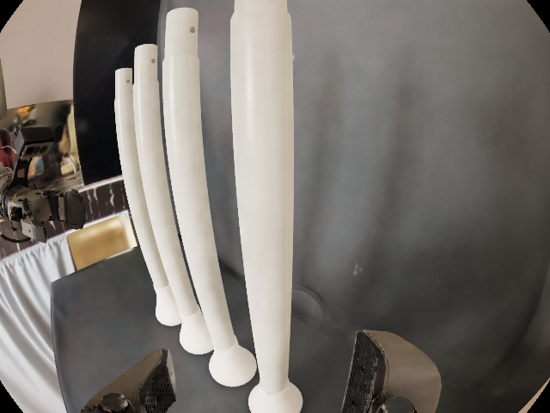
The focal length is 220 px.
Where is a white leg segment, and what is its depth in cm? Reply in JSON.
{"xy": [257, 138], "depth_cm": 8.4}
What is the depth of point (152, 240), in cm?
28.4
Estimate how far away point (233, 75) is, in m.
0.079
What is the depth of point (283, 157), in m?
0.089
